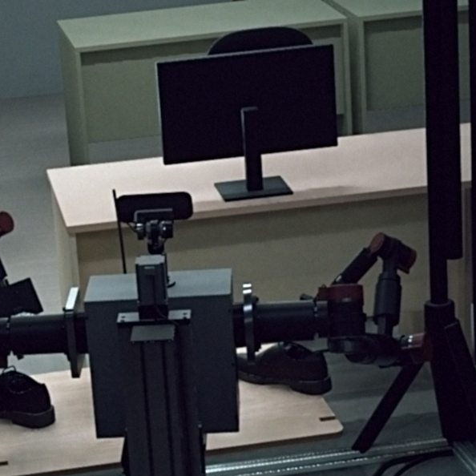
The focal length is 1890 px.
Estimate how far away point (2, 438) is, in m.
4.332
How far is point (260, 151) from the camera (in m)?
5.938
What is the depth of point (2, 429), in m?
4.381
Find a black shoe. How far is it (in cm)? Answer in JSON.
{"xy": [10, 385], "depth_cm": 442.5}
